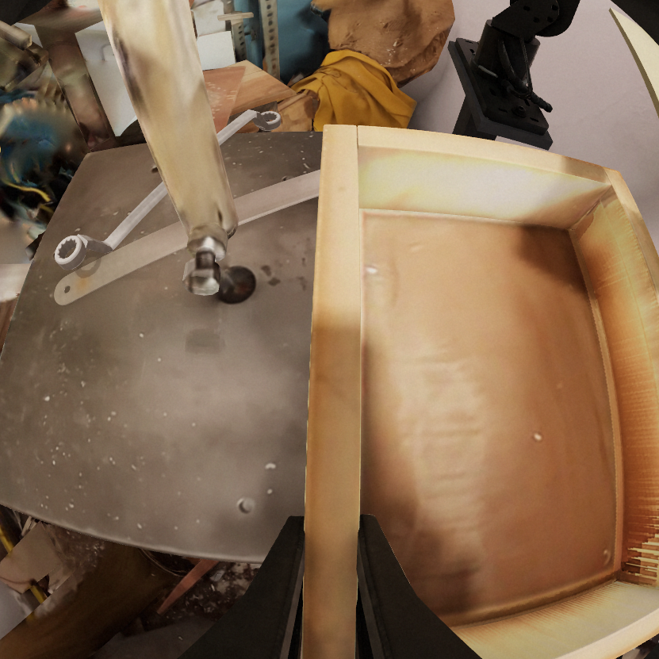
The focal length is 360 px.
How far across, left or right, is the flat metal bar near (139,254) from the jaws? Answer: 129mm left
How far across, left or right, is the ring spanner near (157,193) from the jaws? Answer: 130mm left
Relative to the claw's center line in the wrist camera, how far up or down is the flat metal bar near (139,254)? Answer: 49mm up
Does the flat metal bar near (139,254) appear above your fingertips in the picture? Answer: yes
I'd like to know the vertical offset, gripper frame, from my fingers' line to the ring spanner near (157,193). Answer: 89mm up
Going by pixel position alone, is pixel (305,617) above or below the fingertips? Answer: below
